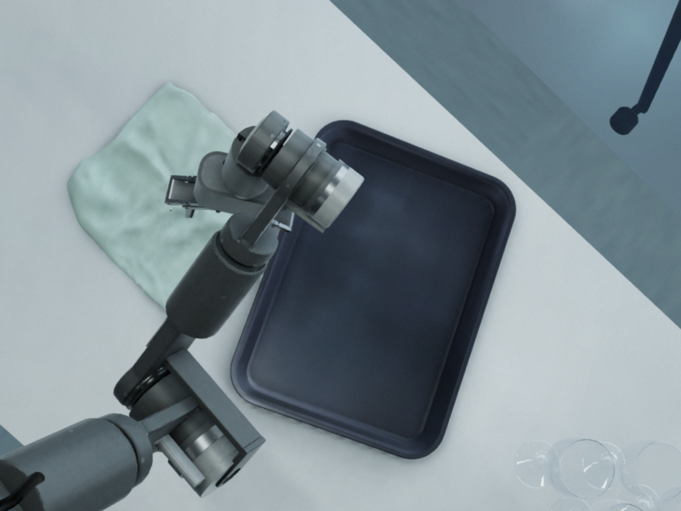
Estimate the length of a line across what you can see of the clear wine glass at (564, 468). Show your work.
Physical size ~ 7.1 cm
Edges: (564, 438), (564, 496)
Size in pixels = 496 - 438 = 58 px
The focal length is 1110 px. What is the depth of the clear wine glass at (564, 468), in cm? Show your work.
Distance = focal length * physical size / size in pixels = 1110 * 7.1 / 58 = 135.9 cm
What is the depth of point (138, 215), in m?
1.472
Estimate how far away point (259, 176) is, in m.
1.008
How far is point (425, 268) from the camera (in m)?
1.544
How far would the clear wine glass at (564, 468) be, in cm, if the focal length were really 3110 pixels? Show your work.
Distance = focal length * physical size / size in pixels = 3110 * 7.1 / 58 = 380.7 cm
